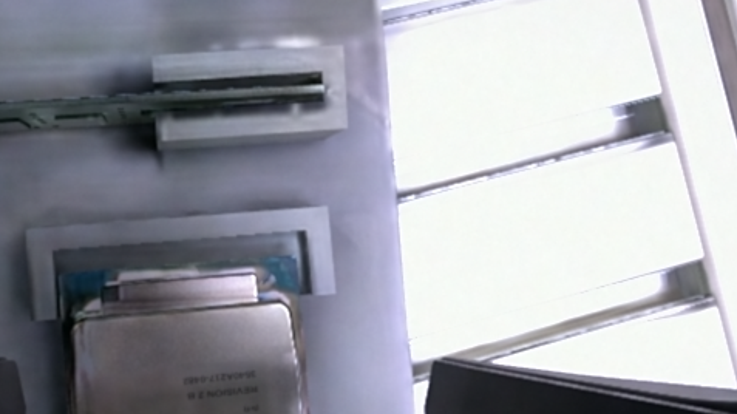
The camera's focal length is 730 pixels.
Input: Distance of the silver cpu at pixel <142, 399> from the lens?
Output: Approximately 13.0 cm.
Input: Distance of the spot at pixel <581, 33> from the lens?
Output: Approximately 18.0 cm.
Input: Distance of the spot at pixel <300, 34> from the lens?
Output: Approximately 15.5 cm.
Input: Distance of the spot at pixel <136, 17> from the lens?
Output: Approximately 14.5 cm.
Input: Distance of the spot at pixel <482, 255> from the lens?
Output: Approximately 17.3 cm.
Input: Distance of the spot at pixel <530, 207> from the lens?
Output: Approximately 17.6 cm.
